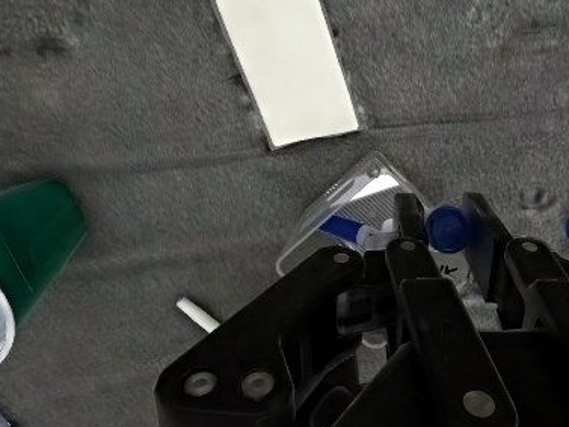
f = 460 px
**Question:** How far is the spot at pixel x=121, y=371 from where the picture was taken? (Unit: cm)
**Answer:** 47.6 cm

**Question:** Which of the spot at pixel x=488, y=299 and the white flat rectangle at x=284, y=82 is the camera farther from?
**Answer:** the white flat rectangle at x=284, y=82

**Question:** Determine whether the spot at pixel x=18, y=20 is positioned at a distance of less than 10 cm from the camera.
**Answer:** no

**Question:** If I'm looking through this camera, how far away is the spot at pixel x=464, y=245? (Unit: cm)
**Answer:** 14.7 cm

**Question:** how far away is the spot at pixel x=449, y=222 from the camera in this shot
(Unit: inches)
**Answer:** 5.9 in

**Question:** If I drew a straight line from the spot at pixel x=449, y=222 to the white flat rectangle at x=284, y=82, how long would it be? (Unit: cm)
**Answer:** 20.6 cm

